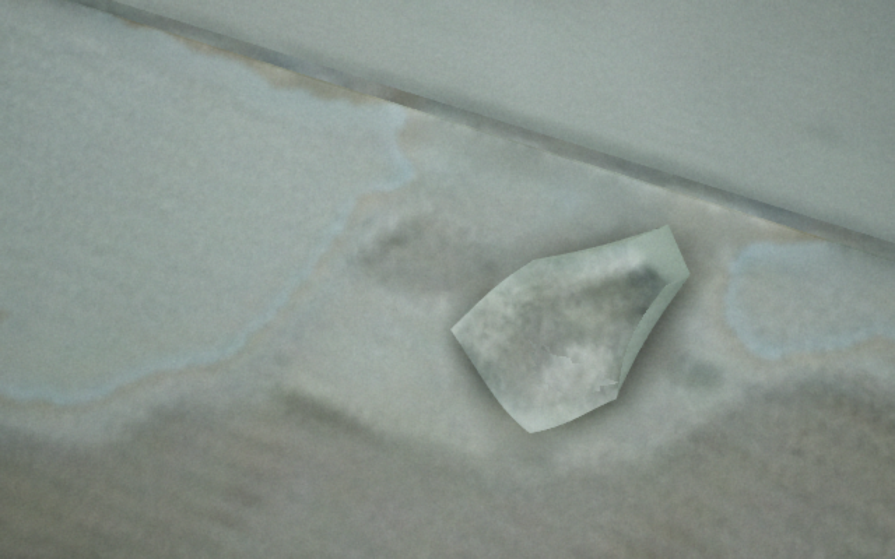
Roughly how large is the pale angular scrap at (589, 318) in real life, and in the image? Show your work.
True size ~ 5.0 cm
Edge pixels: (487, 385), (683, 258)
Size in the image = sqrt((683 - 487)**2 + (385 - 258)**2) = 234 px
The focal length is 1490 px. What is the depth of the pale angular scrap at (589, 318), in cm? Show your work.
Distance from the camera = focal length * true size / size in the image = 1490 * 5.0 / 234 = 31.8 cm
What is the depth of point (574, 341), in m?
0.297
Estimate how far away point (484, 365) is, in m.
0.303
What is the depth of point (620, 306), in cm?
30.1
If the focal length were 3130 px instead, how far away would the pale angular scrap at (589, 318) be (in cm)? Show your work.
Distance from the camera = focal length * true size / size in the image = 3130 * 5.0 / 234 = 66.9 cm
